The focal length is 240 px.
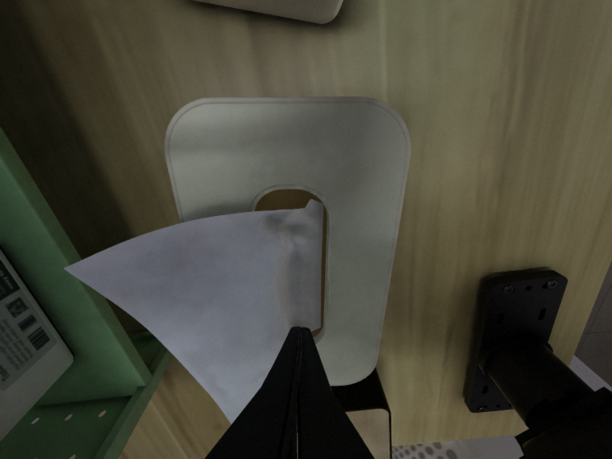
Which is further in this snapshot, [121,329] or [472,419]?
[472,419]

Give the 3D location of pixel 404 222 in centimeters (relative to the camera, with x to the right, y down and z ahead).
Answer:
(8.9, -0.6, 22.1)

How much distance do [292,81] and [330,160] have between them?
0.334 feet

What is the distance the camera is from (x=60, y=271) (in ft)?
0.53

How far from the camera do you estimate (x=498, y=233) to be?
0.23m

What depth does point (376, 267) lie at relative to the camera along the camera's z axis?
5.28 inches

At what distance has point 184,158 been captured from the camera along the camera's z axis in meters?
0.11

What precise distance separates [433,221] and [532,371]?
0.535ft

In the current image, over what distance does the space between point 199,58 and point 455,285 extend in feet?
0.98

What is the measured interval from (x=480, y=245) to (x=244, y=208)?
22.6cm

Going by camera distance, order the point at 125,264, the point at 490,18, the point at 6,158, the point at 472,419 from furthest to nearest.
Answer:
the point at 472,419, the point at 490,18, the point at 6,158, the point at 125,264

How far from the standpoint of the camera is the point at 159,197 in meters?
0.21

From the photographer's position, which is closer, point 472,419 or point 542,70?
point 542,70

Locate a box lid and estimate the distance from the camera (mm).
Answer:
[361, 208], 120 mm

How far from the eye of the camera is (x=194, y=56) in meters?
0.17

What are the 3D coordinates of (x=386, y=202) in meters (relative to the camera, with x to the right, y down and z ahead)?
(0.039, -0.013, 0.119)

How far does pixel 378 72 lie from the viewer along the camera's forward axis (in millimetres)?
174

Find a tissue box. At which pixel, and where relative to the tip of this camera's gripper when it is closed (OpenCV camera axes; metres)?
(378, 102), offset (0.033, -0.096, 0.009)

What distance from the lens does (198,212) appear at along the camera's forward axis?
12.1 centimetres
